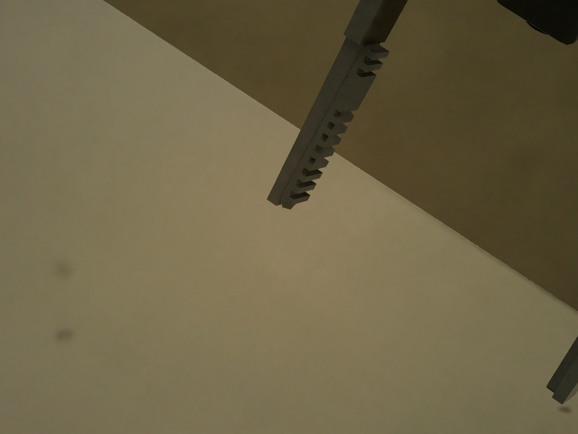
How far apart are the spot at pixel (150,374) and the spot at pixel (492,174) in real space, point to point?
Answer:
87.1 cm
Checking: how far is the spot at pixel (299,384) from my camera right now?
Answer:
77.6 cm
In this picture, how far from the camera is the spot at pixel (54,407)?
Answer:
77.9 cm
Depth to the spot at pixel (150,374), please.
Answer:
78.2 cm
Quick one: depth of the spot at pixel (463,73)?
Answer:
165.6 cm
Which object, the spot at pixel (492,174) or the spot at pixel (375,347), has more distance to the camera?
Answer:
The spot at pixel (492,174)
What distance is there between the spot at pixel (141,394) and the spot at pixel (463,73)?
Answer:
92.5 cm
